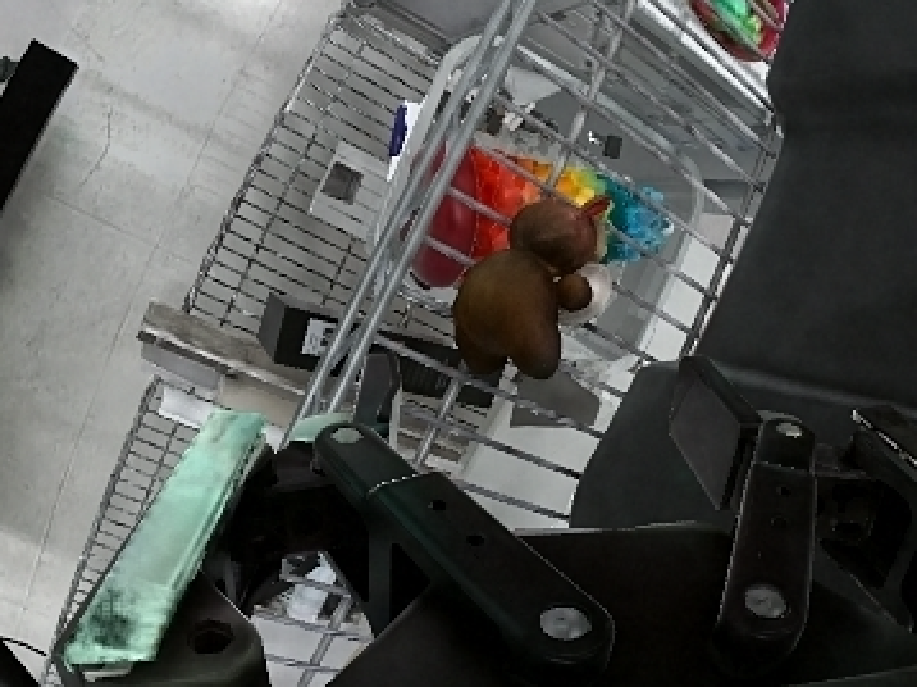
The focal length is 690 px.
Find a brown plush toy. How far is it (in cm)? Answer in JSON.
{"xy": [523, 311], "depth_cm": 21.2}
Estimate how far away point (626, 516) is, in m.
0.243
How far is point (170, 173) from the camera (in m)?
0.886
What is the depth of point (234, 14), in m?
0.889
